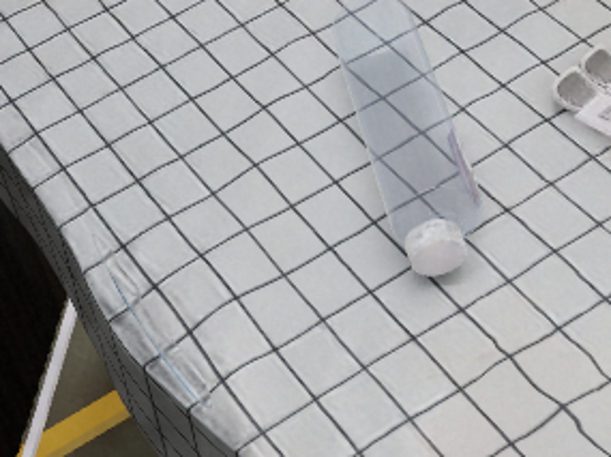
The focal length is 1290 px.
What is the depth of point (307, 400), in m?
0.813
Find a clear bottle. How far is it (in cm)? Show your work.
Location: (425, 138)
Edges: (362, 135), (446, 107)
Span in pixels = √((446 − 362)² + (135 − 107)²) = 89 px
Actual span ≈ 6.0 cm
Distance = focal length × actual span ÷ span in pixels = 1290 × 6.0 ÷ 89 = 87.0 cm
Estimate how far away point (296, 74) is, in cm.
101.0
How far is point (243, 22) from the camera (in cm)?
106.1
